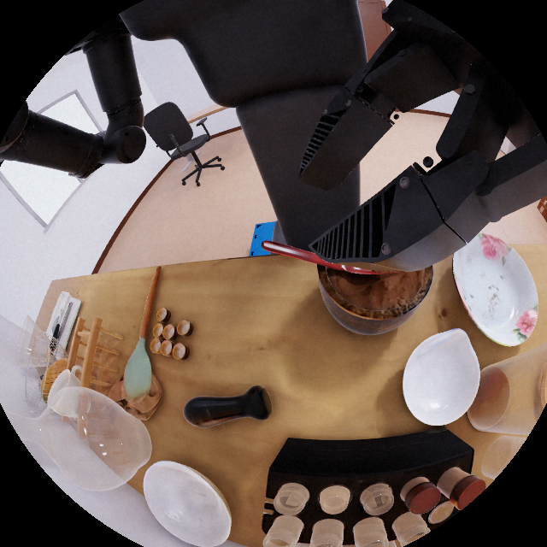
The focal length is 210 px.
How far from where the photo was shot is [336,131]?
8.6 centimetres

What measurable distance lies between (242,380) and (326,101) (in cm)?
40.6

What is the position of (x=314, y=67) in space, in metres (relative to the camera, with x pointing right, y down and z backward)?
(0.050, -0.248, -0.160)

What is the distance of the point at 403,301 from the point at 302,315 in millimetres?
153

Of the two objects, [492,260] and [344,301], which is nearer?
[344,301]

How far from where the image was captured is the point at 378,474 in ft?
0.351

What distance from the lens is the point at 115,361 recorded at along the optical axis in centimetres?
34.8

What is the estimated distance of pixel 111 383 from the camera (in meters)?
0.321

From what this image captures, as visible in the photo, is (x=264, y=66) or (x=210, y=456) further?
(x=210, y=456)

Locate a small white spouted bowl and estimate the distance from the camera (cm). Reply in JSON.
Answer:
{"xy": [455, 383], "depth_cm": 17.1}

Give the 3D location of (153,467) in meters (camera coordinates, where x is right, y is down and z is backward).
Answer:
(-0.174, 0.282, -0.171)

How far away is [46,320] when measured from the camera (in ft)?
1.954

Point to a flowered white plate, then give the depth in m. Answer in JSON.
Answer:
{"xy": [497, 306], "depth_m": 0.193}

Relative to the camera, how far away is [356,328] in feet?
0.717

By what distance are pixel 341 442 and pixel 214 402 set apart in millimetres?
168

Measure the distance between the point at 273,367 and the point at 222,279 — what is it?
18.9 centimetres

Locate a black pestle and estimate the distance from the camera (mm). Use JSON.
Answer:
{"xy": [202, 409], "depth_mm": 218}

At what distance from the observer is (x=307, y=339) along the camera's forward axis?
0.281 m

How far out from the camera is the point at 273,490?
4.80 inches
